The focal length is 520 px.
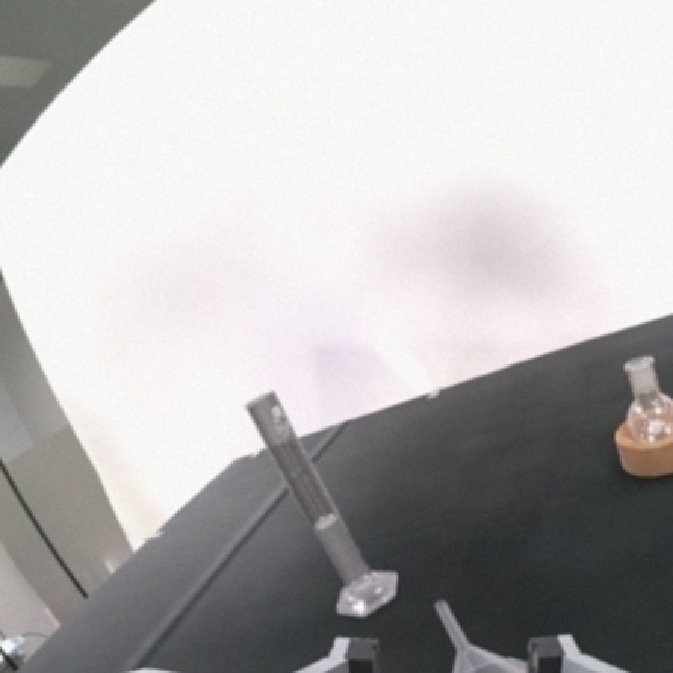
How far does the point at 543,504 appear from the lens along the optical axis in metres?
0.42

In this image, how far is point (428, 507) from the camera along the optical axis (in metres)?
0.53

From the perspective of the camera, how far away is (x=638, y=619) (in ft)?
0.78

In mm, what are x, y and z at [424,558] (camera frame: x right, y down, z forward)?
(76, 200, 431)

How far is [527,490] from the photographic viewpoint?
1.508ft

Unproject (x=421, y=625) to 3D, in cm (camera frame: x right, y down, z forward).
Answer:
(5.9, 21.6, 34.1)

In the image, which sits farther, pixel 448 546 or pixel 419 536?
pixel 419 536

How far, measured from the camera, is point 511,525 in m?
0.41

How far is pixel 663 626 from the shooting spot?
22.2 cm

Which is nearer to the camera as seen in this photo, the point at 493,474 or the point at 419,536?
the point at 419,536

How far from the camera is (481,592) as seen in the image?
1.134 ft

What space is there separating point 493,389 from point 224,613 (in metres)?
0.55

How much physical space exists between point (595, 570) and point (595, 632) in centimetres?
6.2

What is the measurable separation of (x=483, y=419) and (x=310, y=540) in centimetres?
30.0

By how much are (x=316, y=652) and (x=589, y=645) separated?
223 mm

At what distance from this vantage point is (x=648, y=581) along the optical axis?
26.4cm

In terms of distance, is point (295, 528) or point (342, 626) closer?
point (342, 626)
